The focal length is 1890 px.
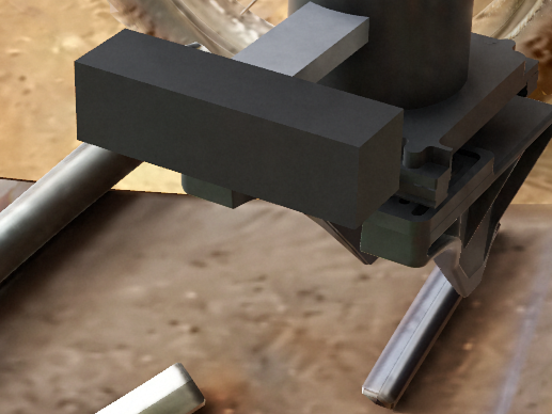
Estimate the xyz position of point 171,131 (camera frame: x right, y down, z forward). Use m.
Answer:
(-0.029, -0.021, 0.518)

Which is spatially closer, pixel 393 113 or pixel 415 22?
pixel 393 113

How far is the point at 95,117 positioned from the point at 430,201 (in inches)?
3.97

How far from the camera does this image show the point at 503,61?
60.0cm

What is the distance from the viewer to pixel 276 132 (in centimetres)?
49.9

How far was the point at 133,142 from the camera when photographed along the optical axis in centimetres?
52.7

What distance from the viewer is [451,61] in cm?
57.1

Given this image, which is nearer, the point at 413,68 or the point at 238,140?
the point at 238,140

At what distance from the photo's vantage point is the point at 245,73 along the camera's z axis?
0.52 meters

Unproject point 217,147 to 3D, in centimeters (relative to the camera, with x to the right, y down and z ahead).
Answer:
(-1.6, -1.6, 51.2)

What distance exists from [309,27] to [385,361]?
0.584 ft

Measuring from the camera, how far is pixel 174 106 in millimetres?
513

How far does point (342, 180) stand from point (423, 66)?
0.08 metres

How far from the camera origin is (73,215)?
0.78m

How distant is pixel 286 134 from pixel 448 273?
0.521 feet

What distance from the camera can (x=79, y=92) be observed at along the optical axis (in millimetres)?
529

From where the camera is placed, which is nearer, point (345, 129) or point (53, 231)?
point (345, 129)
